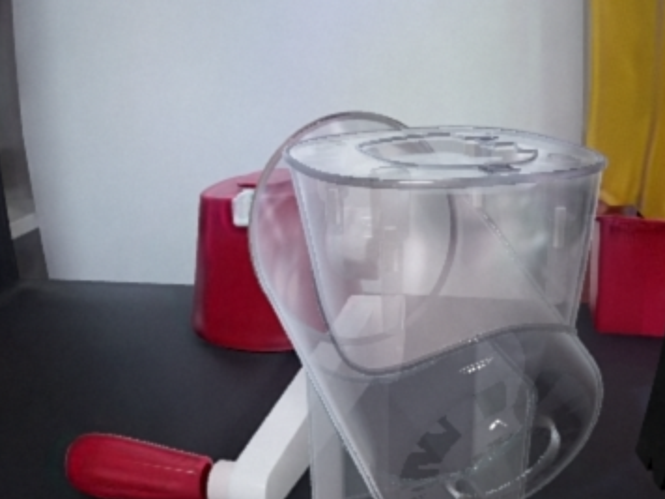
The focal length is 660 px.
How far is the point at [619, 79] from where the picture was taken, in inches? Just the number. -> 15.7
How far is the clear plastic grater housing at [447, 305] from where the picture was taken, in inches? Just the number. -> 5.6
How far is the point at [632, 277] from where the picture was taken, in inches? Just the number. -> 14.5
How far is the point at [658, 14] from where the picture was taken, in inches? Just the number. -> 14.9
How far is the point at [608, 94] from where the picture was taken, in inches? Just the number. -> 15.9
